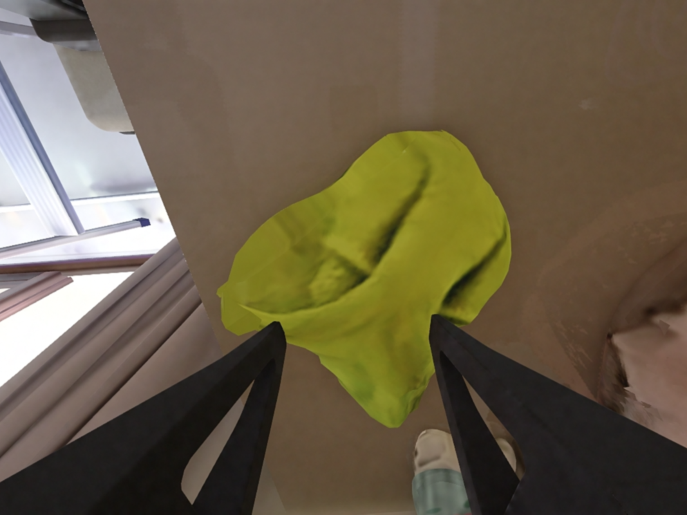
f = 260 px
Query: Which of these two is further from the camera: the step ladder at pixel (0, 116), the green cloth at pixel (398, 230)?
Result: the step ladder
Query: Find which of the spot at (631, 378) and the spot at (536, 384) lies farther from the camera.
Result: the spot at (631, 378)
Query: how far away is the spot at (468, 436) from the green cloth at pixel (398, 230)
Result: approx. 0.07 m
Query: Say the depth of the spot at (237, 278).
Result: approx. 0.11 m
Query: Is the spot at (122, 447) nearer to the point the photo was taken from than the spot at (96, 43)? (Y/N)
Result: Y
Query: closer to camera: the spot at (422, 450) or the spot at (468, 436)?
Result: the spot at (468, 436)
